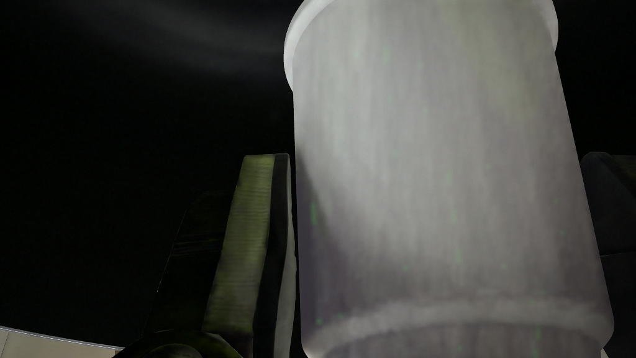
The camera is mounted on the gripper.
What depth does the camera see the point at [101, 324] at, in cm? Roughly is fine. 14
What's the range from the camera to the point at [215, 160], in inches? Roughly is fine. 7
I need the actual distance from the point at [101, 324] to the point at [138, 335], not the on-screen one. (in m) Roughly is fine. 0.01
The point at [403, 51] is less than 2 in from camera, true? No
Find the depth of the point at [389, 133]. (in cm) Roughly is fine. 7
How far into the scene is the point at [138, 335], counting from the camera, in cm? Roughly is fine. 14
